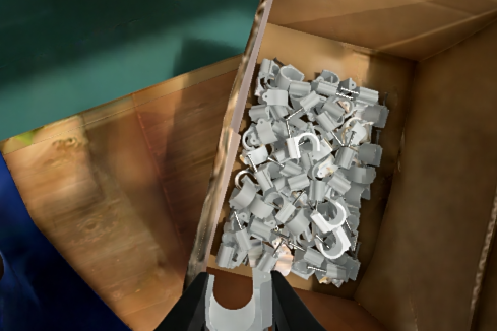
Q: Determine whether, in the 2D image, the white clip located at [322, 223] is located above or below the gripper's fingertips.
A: above
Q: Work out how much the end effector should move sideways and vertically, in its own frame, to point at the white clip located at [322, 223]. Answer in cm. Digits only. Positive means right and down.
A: (+6.1, +4.3)
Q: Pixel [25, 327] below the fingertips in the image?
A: yes
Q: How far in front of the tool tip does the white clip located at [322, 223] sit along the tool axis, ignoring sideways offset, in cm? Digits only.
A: 10.1
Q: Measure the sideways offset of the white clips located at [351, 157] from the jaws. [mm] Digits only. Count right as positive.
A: +88
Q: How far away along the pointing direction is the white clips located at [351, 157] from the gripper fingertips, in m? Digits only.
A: 0.130
